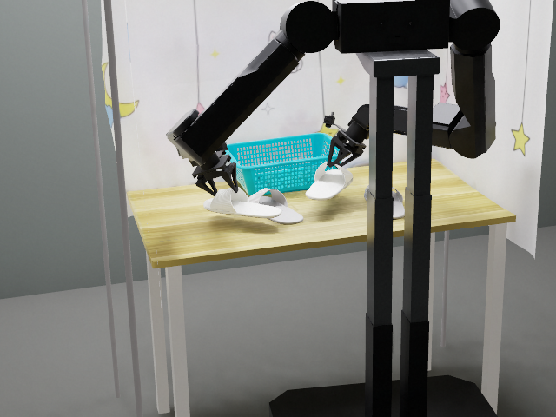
Give the depth of the blue plastic basket located at x=284, y=179 relative to the camera. Use metres. Digits only. 2.99
For the white slipper located at x=327, y=180 and the surface at x=413, y=254, how much farther from the camera is the first (metres)? Digits only. 0.44
Measure the surface at x=413, y=254 to the blue plastic basket located at x=284, y=179, straight line. Use metres. Digits only. 0.66
What's the distance to the surface at x=370, y=2 from the camera position (metres)? Digits only. 2.33
what depth is the surface at x=476, y=149 at
Use metres. Digits only. 2.66
Quick one: depth of the surface at x=339, y=187 (metres)? Digits only. 2.84
distance camera the surface at x=452, y=408
Use metres. Digits only. 2.79
how far away is the surface at x=342, y=133 from the camera in this shot
Use metres. Digits only. 2.83
